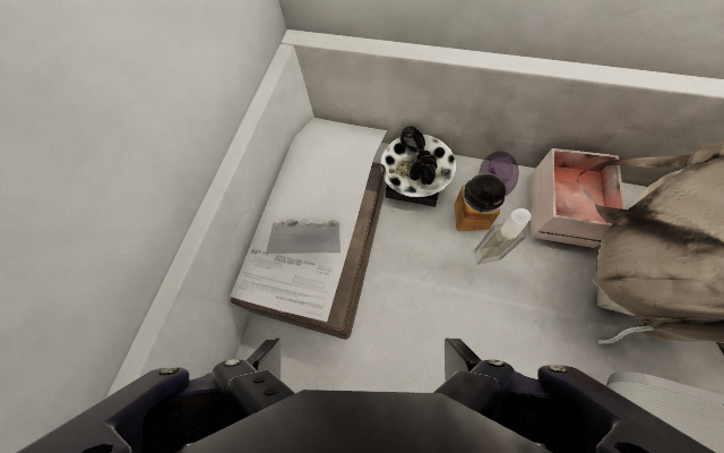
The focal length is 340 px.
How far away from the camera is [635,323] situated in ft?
1.254

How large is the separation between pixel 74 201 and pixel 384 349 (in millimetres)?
315

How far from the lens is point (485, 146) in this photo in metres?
0.457

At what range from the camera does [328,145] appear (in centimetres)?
41.9

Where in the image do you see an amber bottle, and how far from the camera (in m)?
[467,214], 0.399 m

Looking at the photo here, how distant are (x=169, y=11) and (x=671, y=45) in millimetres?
422

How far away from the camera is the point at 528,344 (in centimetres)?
38.1

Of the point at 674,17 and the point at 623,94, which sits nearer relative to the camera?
the point at 674,17

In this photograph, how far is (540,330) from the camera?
15.20 inches

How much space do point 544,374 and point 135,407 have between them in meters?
0.119

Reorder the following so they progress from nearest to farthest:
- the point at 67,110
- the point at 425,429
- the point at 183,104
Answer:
the point at 425,429 < the point at 67,110 < the point at 183,104

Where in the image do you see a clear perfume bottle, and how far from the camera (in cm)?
(492,248), 36.2 cm

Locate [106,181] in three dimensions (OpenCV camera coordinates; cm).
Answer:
(-16.1, -2.8, 21.3)

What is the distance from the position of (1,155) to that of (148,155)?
8.5 cm

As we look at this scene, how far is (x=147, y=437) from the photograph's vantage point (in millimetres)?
105

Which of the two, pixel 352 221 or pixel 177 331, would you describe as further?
pixel 352 221

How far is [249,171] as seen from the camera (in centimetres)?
34.3

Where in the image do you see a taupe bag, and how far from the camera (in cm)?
[675, 215], 30.2 cm

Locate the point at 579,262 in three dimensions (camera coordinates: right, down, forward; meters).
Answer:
(0.268, 0.044, 0.414)

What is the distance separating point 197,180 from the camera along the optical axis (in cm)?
29.6

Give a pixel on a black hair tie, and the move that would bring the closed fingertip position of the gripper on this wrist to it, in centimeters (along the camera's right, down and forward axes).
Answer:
(429, 165), offset (8.4, -14.0, 25.4)
